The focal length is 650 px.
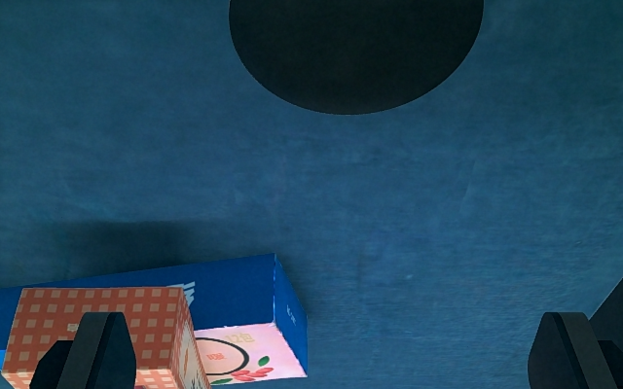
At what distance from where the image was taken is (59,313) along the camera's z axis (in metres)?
0.35

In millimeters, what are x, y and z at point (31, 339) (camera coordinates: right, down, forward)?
(-149, 78, 344)

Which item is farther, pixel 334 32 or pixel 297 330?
pixel 297 330

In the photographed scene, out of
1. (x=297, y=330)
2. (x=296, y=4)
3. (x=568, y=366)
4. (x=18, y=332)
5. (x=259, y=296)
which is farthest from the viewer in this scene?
(x=297, y=330)

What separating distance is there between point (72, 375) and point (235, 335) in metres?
0.30

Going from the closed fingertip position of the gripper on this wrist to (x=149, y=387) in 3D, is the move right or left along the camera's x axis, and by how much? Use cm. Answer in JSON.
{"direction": "left", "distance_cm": 9.3}

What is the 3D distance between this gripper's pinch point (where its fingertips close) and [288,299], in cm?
31.2

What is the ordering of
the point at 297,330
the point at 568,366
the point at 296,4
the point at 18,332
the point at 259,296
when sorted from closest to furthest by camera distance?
the point at 568,366
the point at 296,4
the point at 18,332
the point at 259,296
the point at 297,330

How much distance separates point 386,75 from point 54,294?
0.858 ft

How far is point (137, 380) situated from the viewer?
0.34 metres

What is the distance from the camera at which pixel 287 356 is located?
0.44 m

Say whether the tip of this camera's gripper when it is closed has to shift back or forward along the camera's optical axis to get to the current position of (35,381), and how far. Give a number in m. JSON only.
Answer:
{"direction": "back", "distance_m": 0.021}

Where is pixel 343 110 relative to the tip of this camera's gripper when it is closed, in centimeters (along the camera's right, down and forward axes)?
(0.5, -5.1, 4.9)

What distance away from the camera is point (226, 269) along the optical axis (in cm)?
43.0

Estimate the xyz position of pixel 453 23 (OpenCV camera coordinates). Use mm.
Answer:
(36, -44, 165)

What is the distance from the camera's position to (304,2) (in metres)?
0.16

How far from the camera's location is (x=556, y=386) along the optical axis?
12.4cm

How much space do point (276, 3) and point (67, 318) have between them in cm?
25.7

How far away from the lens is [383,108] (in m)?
0.19

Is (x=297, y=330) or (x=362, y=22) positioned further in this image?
(x=297, y=330)

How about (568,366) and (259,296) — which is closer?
(568,366)

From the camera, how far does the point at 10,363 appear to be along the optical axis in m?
0.34

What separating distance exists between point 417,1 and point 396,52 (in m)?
0.02

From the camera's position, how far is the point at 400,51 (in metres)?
0.17

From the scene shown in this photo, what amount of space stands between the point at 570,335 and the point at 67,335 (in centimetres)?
29.2

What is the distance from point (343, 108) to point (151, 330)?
8.35 inches

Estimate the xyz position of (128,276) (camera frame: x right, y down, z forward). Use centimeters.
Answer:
(-12.5, 5.7, 44.3)
